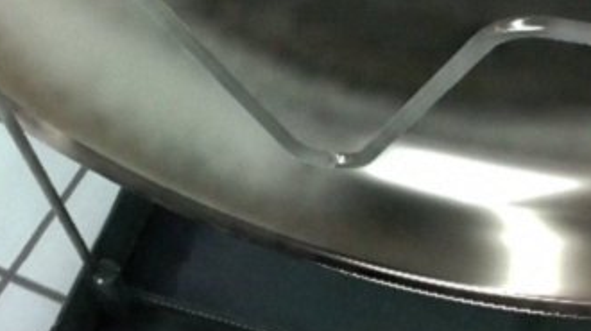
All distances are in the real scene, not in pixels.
Q1. What's the distance between point (24,95) and point (106,24)?
A1. ~1.0 in

Q2. Tell me how far it is between point (156,83) and point (231,120).
A2. ~0.8 in

Q3. From where this photo was taken, how far away is point (251,161)?
A3. ~10.4 in

Q4. Give me the depth of point (231,120).
A4. ~10.4 in

